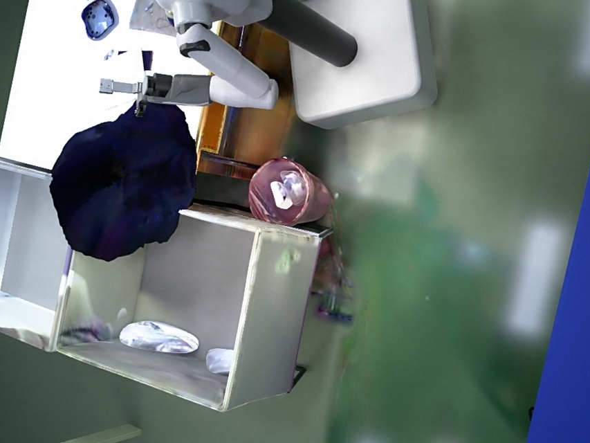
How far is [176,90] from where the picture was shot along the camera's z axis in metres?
2.17

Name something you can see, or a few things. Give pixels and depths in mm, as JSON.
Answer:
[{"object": "dark navy cloth", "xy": [119, 192], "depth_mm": 2564}, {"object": "dark blue tray", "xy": [97, 25], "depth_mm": 2786}]

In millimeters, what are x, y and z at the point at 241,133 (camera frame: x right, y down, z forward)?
(-214, -349, 2939)

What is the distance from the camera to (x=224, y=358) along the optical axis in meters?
2.70

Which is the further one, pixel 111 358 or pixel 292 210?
pixel 292 210

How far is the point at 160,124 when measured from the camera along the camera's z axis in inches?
99.99

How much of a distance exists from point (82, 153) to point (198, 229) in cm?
52.1

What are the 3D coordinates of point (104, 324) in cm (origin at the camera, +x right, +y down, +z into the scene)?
(-74.0, 39.8, 289.0)

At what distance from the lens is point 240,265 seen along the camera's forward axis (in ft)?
9.17

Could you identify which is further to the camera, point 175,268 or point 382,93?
point 175,268

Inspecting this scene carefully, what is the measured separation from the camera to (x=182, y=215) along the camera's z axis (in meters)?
2.94

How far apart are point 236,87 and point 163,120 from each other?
1.755 feet

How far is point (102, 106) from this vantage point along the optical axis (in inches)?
107.71

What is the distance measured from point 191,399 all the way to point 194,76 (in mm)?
1028

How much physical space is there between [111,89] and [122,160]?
15.34 inches

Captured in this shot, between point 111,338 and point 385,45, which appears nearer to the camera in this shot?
point 385,45

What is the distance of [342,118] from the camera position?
9.405ft

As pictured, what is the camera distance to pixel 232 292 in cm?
280.7
